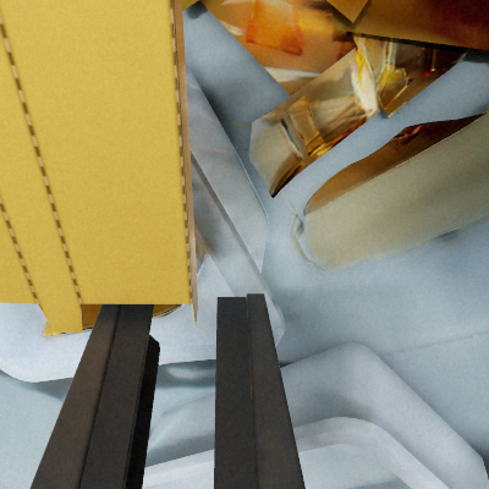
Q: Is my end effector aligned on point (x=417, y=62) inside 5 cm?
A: No.
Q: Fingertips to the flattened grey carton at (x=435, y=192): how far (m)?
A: Roughly 0.180 m.
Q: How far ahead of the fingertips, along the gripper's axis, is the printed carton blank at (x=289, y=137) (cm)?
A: Roughly 16.5 cm.
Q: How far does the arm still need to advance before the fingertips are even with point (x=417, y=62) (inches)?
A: Roughly 5.7 in.
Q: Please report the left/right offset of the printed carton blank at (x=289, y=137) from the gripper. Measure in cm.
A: Right: 4.7 cm.
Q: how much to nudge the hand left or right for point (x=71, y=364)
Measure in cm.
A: Left: 9.7 cm.
